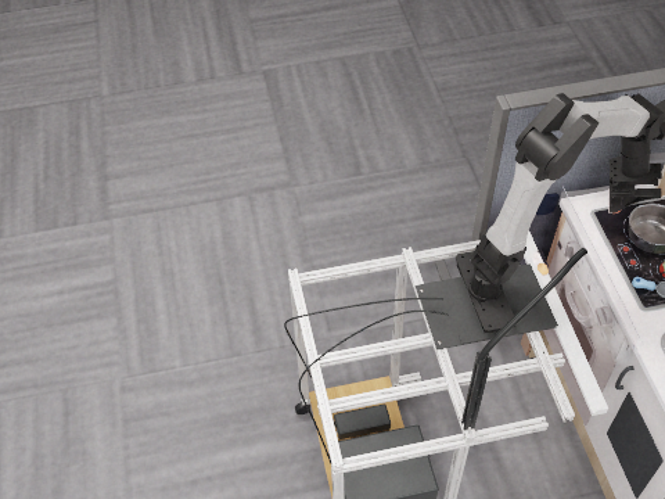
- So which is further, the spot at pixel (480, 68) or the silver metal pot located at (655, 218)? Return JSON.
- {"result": "spot at pixel (480, 68)"}
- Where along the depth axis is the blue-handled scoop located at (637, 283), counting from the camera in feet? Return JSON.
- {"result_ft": 5.8}
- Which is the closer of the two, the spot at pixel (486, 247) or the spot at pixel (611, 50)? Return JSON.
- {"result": "spot at pixel (486, 247)"}
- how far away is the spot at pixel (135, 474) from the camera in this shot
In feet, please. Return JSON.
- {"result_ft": 7.3}
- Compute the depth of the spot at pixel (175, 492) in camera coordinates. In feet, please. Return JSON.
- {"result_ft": 7.2}
